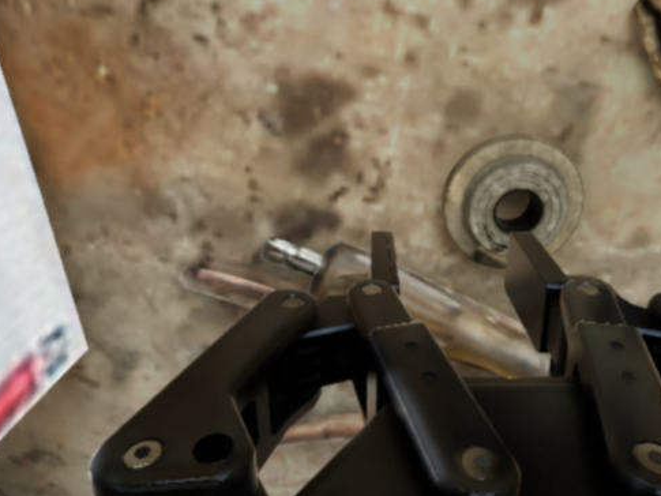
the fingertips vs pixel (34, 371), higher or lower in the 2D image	higher
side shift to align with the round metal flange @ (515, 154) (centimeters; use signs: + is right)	+3
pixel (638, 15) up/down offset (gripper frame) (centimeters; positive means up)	+7
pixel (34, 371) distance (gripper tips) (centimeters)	18
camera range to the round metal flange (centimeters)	21
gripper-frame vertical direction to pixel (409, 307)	down
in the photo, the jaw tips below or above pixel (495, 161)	below
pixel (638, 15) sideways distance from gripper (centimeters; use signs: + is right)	+7
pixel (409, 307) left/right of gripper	left
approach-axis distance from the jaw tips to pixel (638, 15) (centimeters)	5
